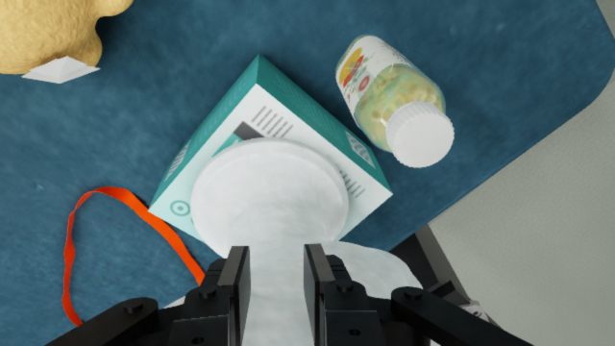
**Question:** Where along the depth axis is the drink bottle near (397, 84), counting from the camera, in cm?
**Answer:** Approx. 26.1 cm

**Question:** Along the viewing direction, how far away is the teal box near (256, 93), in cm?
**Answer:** Approx. 30.1 cm

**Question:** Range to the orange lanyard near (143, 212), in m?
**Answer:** Approx. 0.459 m

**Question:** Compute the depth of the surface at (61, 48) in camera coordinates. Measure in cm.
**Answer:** Approx. 28.3 cm

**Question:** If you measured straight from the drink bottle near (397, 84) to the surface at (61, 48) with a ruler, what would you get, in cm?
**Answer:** Approx. 24.8 cm

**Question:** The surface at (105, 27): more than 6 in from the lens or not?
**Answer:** Yes

